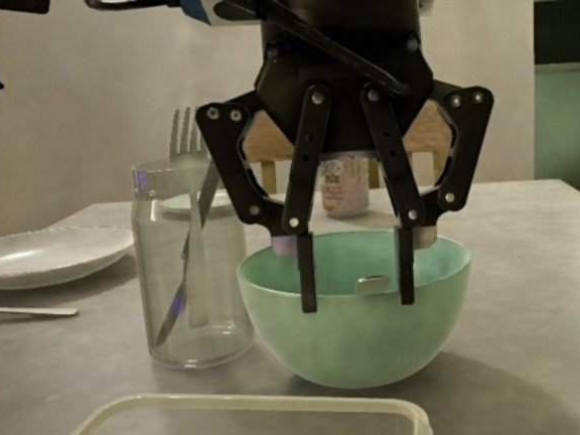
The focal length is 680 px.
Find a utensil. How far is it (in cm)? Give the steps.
Location: (370, 289)
Endpoints: (355, 287), (389, 283)
Apparent size = √((389 − 355)² + (287 − 283)²) = 34 px
Physical size ≈ 1.6 cm
Depth = focal length × physical size / apparent size = 680 × 1.6 / 34 = 32.0 cm
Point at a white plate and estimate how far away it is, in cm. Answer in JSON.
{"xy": [97, 250], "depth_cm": 77.1}
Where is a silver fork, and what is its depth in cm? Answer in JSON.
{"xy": [193, 160], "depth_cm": 44.0}
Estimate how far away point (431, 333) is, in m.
0.391
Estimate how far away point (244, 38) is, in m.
1.853
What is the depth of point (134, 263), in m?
0.738
